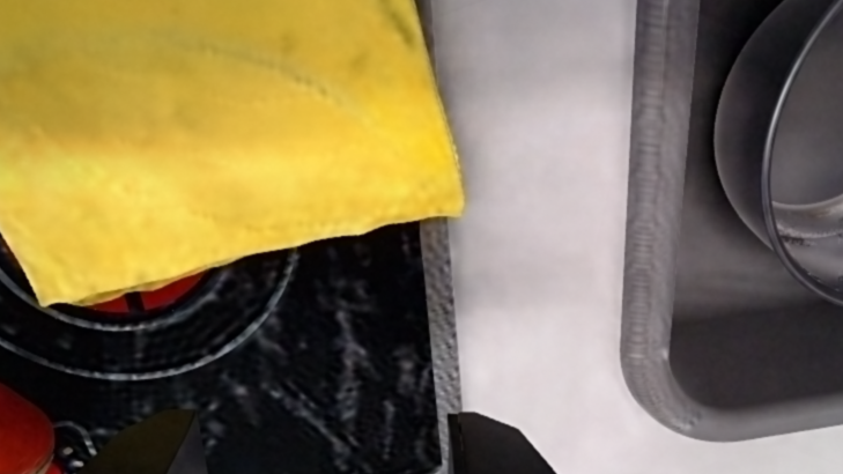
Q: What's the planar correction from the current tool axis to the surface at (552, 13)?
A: It's 1.8 inches to the right and 2.5 inches up in the gripper's frame.
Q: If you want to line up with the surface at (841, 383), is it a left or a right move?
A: That's right.
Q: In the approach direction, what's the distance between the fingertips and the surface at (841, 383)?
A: About 3.1 inches along the axis.
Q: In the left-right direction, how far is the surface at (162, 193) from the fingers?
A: Roughly 1.7 inches to the left.
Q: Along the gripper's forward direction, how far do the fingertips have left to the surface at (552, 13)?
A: The surface at (552, 13) is 2.7 inches ahead.
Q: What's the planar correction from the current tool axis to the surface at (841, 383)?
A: The alignment correction needed for the surface at (841, 383) in the gripper frame is 6.1 inches to the right and 1.9 inches down.
